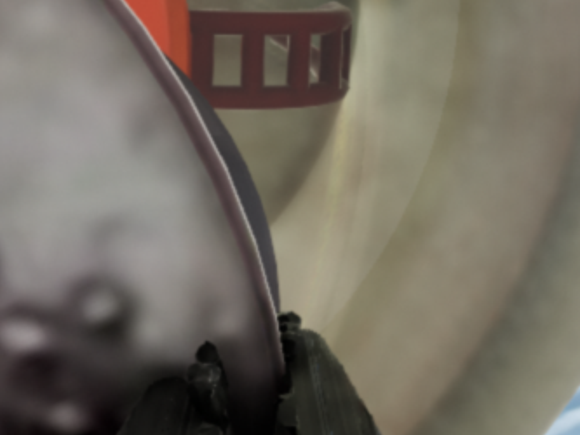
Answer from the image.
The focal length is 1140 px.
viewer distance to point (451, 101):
22.6 cm
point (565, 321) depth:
16.5 cm
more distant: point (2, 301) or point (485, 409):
point (485, 409)
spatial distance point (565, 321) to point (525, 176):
2.6 cm
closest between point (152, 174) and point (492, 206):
point (152, 174)
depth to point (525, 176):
17.9 cm
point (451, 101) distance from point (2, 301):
15.5 cm
